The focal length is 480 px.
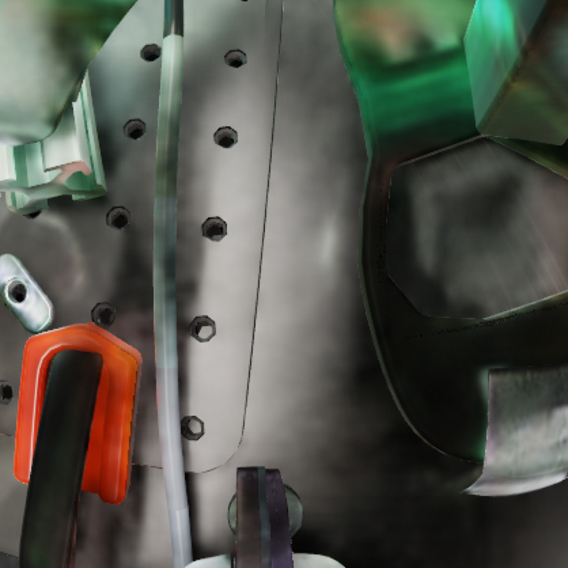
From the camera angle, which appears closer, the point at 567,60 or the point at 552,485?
the point at 567,60

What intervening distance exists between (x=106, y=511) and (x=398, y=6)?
0.183 m

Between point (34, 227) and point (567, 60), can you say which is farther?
point (34, 227)

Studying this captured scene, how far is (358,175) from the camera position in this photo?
0.138m

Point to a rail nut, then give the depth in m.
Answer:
[40,317], 0.111 m

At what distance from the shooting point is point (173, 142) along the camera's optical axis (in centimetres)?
9.3

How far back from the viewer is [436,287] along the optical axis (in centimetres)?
13.7

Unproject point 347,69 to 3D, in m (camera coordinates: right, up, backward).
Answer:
(0.021, 0.067, -0.140)

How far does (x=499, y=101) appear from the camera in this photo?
10.8 centimetres

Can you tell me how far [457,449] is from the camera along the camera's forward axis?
12.5cm

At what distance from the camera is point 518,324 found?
0.430 ft

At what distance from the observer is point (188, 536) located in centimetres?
10.1

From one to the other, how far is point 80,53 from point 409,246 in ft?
0.334

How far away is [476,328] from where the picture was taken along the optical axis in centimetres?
12.9

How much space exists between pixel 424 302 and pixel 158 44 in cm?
10.9

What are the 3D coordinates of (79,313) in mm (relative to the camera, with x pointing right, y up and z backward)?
(-51, -9, -114)
